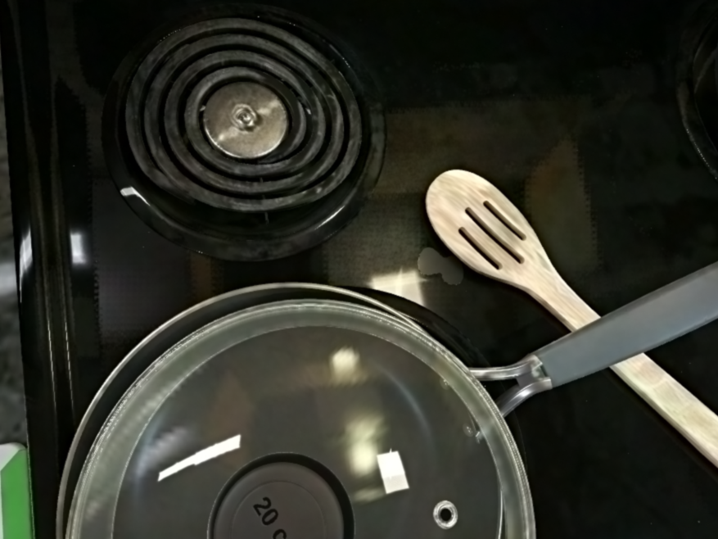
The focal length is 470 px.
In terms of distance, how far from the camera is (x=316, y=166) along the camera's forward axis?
312 millimetres

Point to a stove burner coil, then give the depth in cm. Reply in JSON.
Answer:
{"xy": [240, 129], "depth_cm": 31.2}

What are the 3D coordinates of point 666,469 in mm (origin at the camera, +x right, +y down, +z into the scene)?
(204, 134, 300)

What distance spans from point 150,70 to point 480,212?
0.232 m

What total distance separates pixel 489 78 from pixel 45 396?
0.359 meters

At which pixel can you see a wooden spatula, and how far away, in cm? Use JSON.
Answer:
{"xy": [534, 278], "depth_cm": 31.2}

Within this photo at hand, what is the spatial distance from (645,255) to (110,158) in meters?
0.369

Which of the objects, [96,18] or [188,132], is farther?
[96,18]

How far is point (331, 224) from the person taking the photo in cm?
31.2

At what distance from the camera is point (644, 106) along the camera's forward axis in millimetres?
372

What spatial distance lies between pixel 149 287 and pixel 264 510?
0.183 m

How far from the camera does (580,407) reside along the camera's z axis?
0.304 metres

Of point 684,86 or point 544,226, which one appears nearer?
point 544,226

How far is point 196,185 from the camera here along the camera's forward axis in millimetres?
299

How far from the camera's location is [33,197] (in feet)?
0.958

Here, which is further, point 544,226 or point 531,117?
point 531,117

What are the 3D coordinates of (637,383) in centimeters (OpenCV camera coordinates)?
(18.3, 7.6, 30.2)

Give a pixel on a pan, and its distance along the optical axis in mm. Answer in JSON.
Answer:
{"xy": [568, 358], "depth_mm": 230}

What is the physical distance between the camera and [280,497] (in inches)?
6.14

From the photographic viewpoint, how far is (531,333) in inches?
12.34
